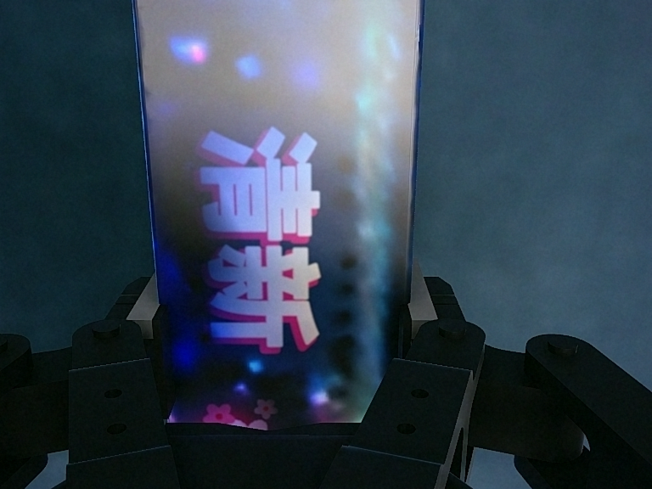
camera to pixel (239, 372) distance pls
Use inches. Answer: ~5.9in.
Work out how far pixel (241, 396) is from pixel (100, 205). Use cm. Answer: ~9.8cm.
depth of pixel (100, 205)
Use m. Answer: ~0.224m.
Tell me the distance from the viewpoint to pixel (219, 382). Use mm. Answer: ~152mm.
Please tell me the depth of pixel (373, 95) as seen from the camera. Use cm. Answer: ~13.2cm.
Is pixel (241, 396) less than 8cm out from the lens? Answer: Nope.
